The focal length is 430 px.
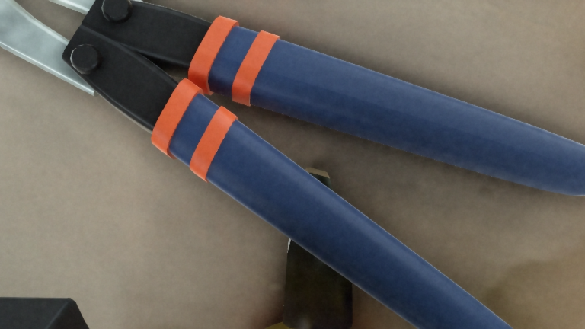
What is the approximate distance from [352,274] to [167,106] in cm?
6.5

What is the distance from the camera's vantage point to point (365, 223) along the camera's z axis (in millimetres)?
113

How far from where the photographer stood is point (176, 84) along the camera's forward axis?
4.51 inches

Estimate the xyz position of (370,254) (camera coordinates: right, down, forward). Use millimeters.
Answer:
(20, 23, 111)

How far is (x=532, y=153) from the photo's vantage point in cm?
12.0

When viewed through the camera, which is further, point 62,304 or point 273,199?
point 273,199

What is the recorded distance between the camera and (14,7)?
12.0 cm

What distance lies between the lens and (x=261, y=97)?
0.12 metres

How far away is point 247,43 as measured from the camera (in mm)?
115

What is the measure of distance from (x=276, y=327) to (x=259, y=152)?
0.06 m

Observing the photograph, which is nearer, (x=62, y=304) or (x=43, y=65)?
(x=62, y=304)

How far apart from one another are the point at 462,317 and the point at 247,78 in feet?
0.28

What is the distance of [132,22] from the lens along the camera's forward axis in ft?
0.38

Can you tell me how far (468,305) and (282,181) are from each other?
0.06 m

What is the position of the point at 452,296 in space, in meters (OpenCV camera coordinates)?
(0.042, 0.035, 0.112)

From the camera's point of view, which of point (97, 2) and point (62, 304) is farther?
point (97, 2)

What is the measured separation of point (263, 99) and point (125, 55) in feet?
0.13

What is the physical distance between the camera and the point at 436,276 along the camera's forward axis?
11.3 centimetres

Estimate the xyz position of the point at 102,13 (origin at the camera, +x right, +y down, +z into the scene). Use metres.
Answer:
(-0.052, -0.041, 0.116)

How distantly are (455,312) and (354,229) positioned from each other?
0.112 feet

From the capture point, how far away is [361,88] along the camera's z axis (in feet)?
0.38
